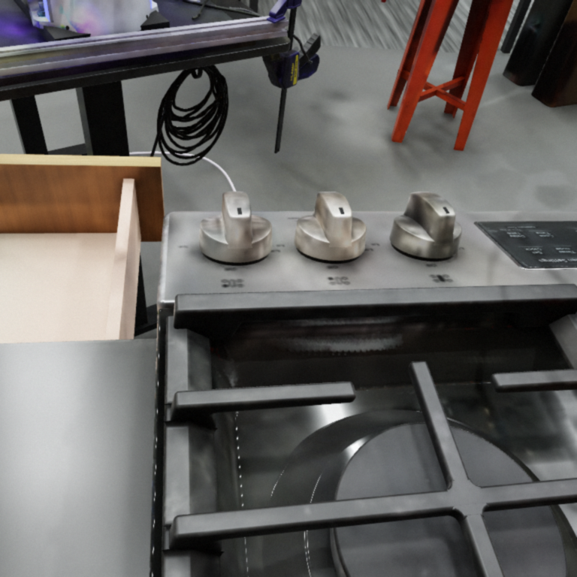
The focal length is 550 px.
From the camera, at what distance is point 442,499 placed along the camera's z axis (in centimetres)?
23.7

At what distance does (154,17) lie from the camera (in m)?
0.826

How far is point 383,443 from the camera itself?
28.5 cm

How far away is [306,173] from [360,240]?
1.710 meters

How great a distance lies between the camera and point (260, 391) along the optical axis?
26.4 centimetres

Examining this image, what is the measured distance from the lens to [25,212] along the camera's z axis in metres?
0.636

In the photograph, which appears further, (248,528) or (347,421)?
(347,421)

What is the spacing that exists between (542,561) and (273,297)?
18.3 cm

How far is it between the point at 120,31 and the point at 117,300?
0.478 metres

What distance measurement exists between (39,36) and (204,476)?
0.768m

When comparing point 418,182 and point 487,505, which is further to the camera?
point 418,182

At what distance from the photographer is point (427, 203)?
15.12 inches

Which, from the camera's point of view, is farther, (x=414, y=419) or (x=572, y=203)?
(x=572, y=203)

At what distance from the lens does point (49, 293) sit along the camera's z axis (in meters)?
0.601

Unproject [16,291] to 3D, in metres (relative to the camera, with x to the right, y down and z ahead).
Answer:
(-0.296, 0.003, 0.598)

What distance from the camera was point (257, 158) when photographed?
207.0 centimetres

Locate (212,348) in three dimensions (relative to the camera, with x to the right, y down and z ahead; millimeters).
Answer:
(-44, 35, 322)
